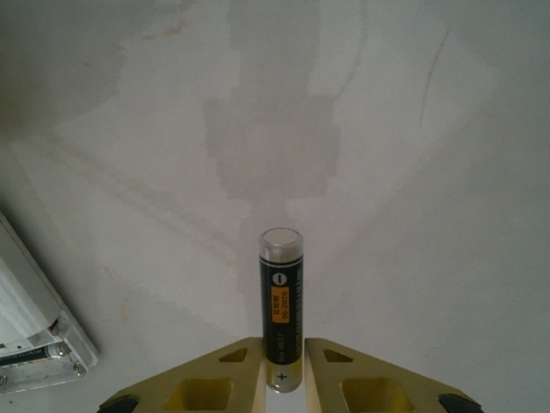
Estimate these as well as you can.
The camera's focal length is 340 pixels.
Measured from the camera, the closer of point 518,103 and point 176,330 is point 518,103.
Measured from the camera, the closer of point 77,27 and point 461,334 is point 77,27.
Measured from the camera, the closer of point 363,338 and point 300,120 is point 300,120.
